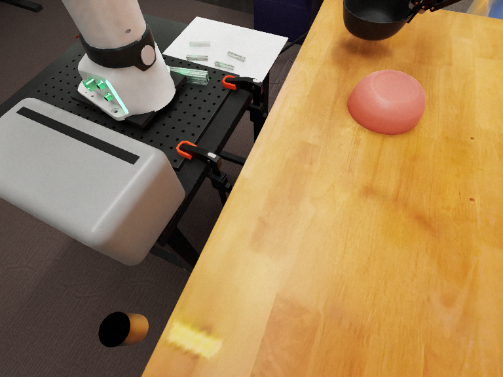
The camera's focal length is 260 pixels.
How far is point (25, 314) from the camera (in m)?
1.104
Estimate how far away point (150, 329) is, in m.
1.065
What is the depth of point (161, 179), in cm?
39.4
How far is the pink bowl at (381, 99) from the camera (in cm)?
55.5
